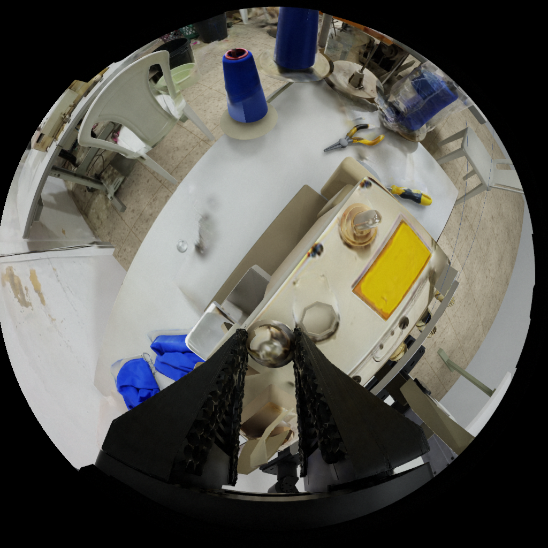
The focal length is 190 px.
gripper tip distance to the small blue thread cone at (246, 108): 12 inches
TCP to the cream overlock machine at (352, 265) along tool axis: 1 inch
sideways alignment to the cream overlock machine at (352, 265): Right by 2 inches
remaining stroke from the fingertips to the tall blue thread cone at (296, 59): 9 inches
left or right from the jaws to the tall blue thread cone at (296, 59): Right
